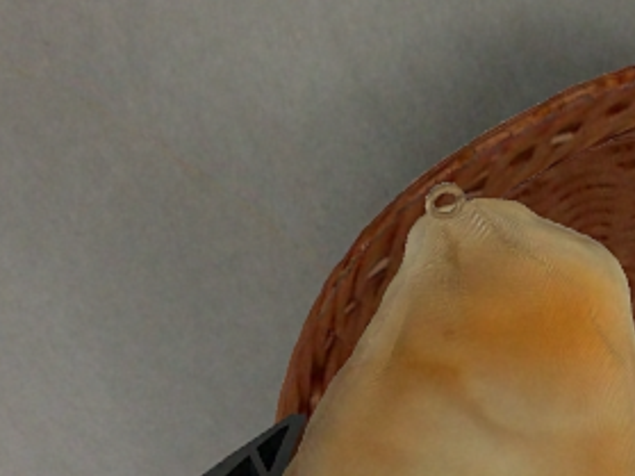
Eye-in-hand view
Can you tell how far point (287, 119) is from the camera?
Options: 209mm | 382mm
209mm
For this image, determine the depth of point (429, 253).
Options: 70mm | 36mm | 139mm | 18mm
70mm
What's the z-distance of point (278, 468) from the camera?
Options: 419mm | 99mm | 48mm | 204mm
99mm
